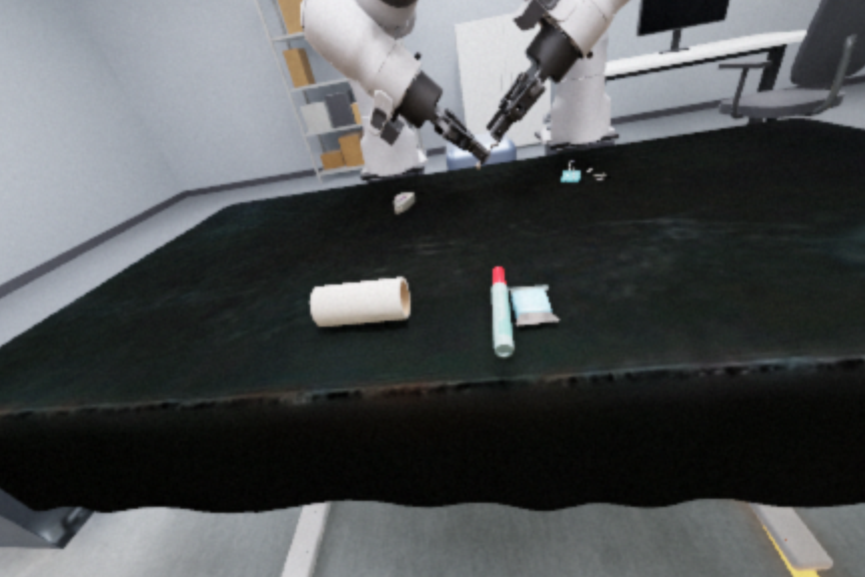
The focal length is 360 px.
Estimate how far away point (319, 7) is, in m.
0.494
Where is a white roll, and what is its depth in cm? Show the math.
Position in the image: (347, 297)
Opposite edges: (310, 307), (410, 297)
Size in the image = sqrt((410 - 310)^2 + (307 - 297)^2) = 100 px
Real size ≈ 10.9 cm
Depth = focal length * real size / size in the image = 360 * 10.9 / 100 = 39.2 cm
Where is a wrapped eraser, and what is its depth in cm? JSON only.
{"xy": [523, 301], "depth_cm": 37.0}
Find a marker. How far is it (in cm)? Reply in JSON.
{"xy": [499, 317], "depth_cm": 34.7}
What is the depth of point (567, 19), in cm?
51.3
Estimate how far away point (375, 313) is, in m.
0.378
